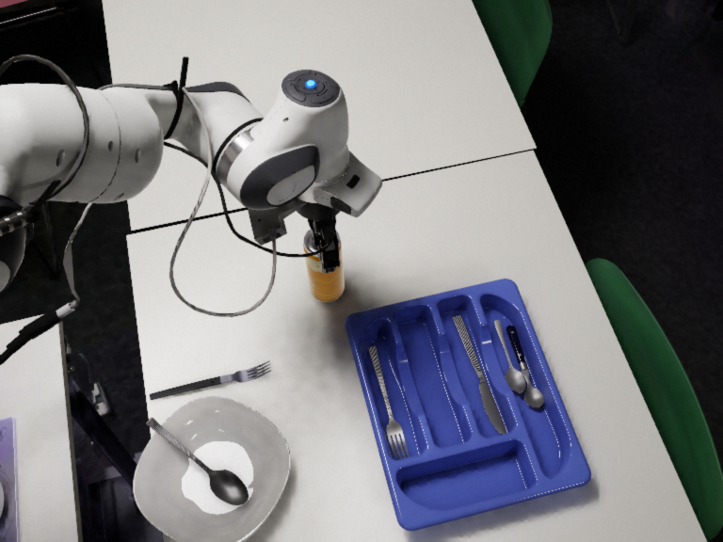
From the viewpoint of this shot, is the steel teaspoon seen at column 515, row 385 under 0.62 m away? Yes or no? No
I want to know how far the knife seen at column 496, row 417 is from the camera. Around 1.28 m
Camera distance of the fork seen at column 393, row 430? Around 1.27 m
For this image, determine the depth of pixel column 323, row 61. Around 1.66 m
Along the viewing direction, how far away is the blue cutlery tray seen at column 489, row 472? Around 1.24 m
Quick one: pixel column 362, row 194 nearer the lens than pixel column 569, row 415? Yes or no? Yes
Which is farther out, the spoon seen at column 222, row 480 or pixel column 444, row 225? Pixel column 444, row 225
